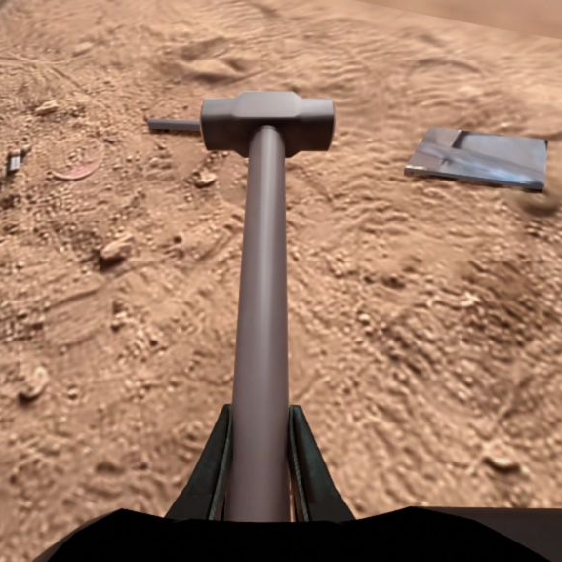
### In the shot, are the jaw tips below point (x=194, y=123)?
Yes.

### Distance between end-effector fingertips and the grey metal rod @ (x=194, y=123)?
Approx. 32.5 centimetres.

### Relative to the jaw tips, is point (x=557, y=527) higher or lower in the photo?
Lower.

